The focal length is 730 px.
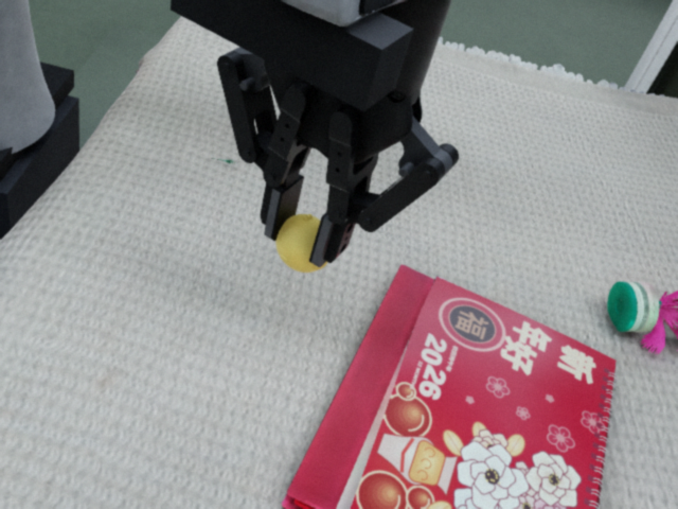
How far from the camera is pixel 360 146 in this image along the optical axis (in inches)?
14.05

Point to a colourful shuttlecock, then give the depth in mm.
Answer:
(629,316), 544 mm

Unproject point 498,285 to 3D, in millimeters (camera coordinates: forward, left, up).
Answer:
(576, -126, -25)

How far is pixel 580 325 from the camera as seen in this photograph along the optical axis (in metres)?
0.564

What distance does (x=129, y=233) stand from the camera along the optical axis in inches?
20.61

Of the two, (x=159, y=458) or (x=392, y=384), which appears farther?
(x=392, y=384)

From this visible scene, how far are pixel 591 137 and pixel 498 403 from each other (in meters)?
0.434

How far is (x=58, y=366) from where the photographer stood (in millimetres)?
431

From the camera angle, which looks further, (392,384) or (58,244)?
(58,244)

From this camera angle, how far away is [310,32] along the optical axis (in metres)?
0.259

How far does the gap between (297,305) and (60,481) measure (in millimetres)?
192

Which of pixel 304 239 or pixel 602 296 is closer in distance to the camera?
pixel 304 239

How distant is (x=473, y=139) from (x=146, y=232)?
1.161 feet

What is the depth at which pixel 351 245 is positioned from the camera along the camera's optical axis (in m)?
0.571

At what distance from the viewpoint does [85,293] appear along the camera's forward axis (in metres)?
0.475

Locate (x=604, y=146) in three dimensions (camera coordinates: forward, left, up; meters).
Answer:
(0.783, -0.284, 0.115)

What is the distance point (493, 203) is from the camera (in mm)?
657

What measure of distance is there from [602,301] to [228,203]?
0.310 m
